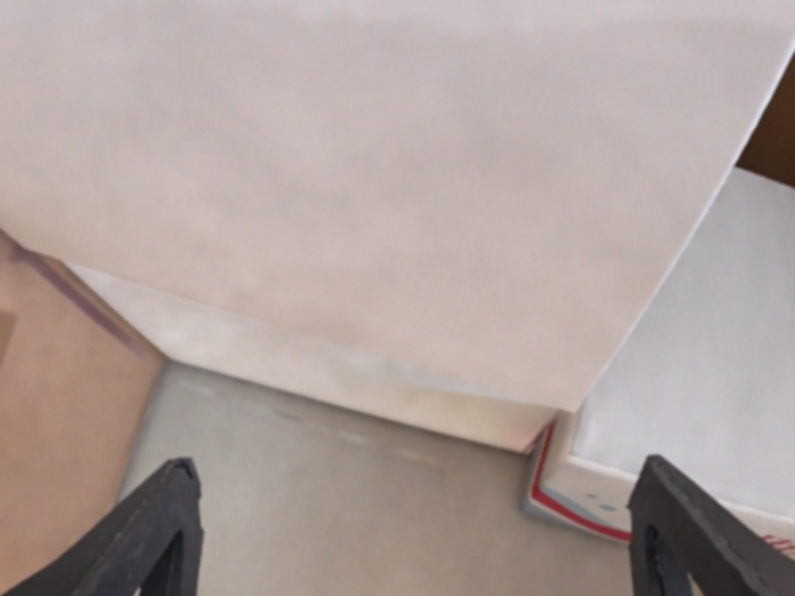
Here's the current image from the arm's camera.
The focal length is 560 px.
From the fingertips, the nearer of the spot at 193,246 and the spot at 638,404 is the spot at 193,246.
